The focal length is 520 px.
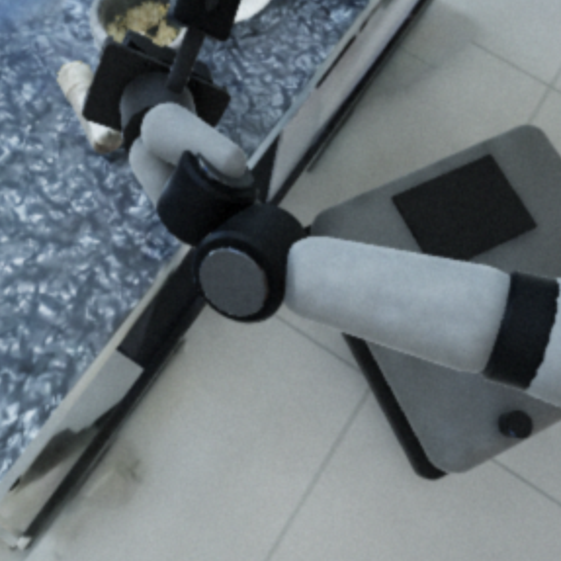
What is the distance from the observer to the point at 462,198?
89.9 cm

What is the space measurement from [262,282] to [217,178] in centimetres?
7.6

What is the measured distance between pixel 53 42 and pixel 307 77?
305 millimetres

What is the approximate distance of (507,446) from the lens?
31.72 inches

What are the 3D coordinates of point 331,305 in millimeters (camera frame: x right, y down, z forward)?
(29, 15, 304)

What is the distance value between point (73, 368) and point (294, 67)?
43.0cm

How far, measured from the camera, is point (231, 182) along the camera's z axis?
33.7 cm

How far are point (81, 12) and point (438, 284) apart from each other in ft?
1.887

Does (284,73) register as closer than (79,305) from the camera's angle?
No

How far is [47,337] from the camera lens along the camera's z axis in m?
0.511

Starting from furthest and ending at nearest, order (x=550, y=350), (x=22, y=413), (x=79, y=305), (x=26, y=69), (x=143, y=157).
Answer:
(x=26, y=69) > (x=79, y=305) > (x=22, y=413) > (x=143, y=157) > (x=550, y=350)

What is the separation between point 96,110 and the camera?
0.400 meters

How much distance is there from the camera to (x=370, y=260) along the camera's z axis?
301mm

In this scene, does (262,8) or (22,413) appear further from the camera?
(262,8)

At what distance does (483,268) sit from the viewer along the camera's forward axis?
29.3 cm

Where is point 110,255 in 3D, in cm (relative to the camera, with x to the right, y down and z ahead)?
(-18.1, -2.7, 54.4)

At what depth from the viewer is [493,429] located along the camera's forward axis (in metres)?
0.796

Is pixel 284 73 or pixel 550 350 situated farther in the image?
pixel 284 73

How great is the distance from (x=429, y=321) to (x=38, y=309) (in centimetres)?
40.3

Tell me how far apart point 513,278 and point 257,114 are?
409mm

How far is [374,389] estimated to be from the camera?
0.910 metres

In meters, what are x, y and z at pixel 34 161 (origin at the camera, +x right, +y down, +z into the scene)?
(-0.273, -0.132, 0.566)

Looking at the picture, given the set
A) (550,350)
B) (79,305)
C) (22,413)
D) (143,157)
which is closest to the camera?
(550,350)
